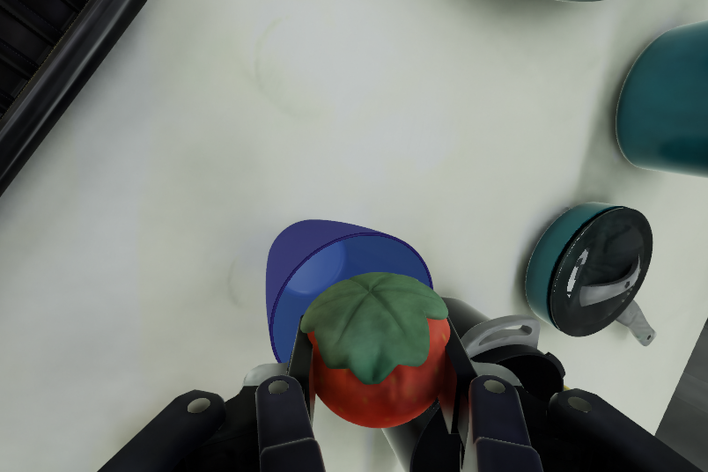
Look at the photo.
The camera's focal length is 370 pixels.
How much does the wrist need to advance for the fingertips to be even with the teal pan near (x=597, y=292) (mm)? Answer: around 133 mm
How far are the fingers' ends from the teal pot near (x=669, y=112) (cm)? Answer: around 27.0 cm
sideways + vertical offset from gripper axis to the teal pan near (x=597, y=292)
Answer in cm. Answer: 18.4 cm to the right, 4.7 cm down
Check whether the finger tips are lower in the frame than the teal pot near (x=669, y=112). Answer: yes
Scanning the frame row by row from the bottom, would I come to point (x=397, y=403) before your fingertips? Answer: yes
